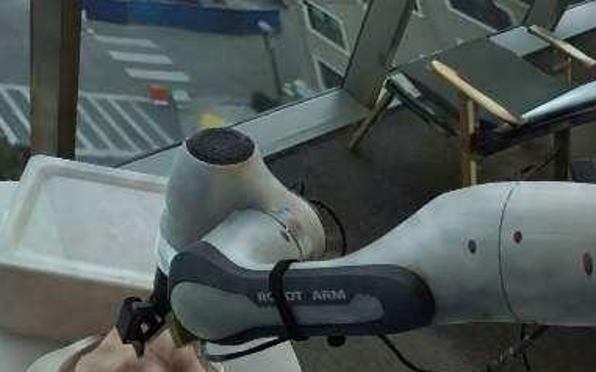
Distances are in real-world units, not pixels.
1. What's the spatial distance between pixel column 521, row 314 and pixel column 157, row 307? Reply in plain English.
The Euclidean distance from pixel column 521, row 314 to pixel column 157, row 307 measures 17.6in.
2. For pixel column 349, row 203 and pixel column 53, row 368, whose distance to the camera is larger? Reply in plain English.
When pixel column 349, row 203 and pixel column 53, row 368 are compared by camera distance, the farther is pixel column 349, row 203.
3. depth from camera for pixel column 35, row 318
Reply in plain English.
The photo places pixel column 35, row 318 at a depth of 45.5in.
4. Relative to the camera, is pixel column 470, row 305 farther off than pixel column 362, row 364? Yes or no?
No
